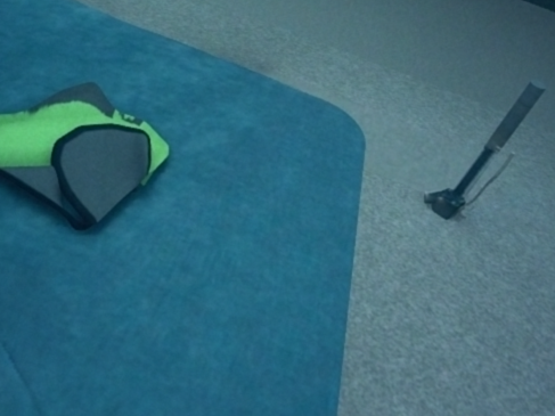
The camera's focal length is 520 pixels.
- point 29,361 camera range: 0.326m
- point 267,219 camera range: 0.492m
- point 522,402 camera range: 1.419m
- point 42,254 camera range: 0.384m
